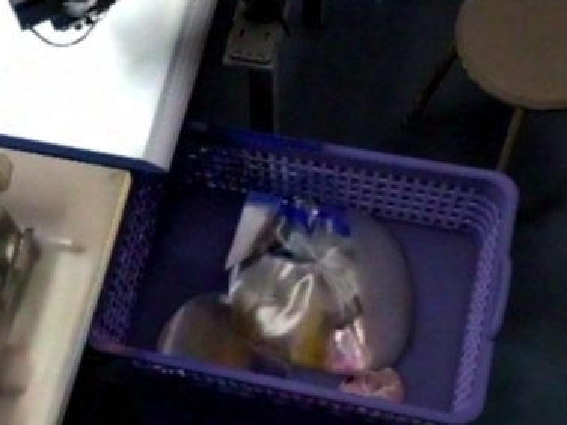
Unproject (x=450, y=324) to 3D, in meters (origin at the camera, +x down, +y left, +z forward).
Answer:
(0.191, -0.280, 2.213)

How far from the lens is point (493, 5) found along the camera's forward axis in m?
2.407

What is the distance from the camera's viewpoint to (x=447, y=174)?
2.139m

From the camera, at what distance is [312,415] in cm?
218.1

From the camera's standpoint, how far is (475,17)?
2.397 m

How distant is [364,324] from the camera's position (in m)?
2.165

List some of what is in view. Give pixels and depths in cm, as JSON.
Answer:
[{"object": "plastic bag", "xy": [291, 266], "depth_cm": 218.1}, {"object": "purple plastic basket", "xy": [181, 256], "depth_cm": 228.0}]

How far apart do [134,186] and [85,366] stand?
1.841 feet

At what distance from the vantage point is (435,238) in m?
2.282

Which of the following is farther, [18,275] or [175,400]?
[175,400]

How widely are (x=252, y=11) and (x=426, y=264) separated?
1.836 ft

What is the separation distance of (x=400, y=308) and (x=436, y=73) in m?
0.598

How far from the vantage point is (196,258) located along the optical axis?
227.8 centimetres

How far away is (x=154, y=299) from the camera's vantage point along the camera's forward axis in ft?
7.372

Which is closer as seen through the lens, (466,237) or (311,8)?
(466,237)

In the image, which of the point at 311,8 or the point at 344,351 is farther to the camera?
the point at 311,8

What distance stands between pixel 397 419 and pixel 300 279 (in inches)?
11.06

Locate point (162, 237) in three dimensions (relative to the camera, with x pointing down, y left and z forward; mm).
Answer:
(45, 218, 2297)
